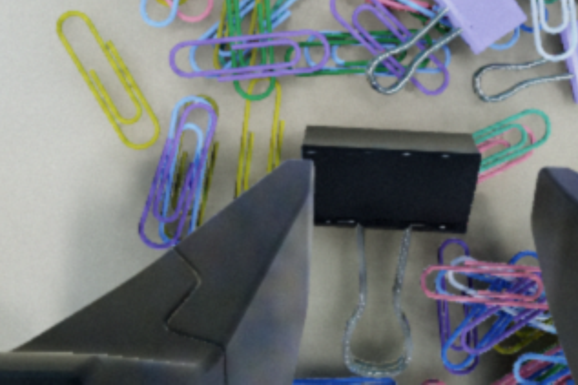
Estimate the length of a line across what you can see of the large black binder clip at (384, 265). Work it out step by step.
Real size ≈ 4.9 cm
Edge pixels: (379, 377), (392, 129)
Size in pixels = √((392 − 379)² + (377 − 129)²) = 248 px
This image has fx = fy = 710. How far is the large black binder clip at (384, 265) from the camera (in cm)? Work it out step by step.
Depth = focal length × real size / size in pixels = 710 × 4.9 / 248 = 14.0 cm
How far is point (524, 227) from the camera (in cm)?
14.6
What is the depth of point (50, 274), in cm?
13.6
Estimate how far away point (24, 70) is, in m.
0.132
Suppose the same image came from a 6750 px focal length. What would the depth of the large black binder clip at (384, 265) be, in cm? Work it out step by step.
Depth = focal length × real size / size in pixels = 6750 × 4.9 / 248 = 133.4 cm
